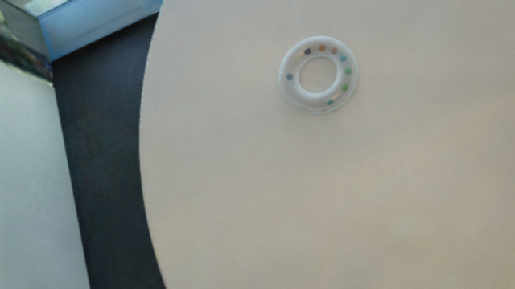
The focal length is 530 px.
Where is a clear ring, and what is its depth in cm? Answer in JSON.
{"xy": [318, 49], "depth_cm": 55.2}
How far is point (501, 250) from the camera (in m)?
0.476
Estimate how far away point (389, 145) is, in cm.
52.7
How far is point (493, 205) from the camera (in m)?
0.485
